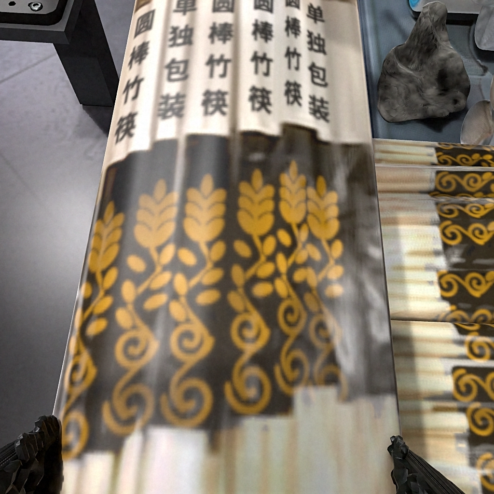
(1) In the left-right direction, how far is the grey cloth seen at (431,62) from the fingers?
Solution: For the fingers to line up with the grey cloth seen at (431,62), the hand should shift 13.4cm to the right.
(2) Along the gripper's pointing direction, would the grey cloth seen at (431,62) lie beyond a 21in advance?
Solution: No.
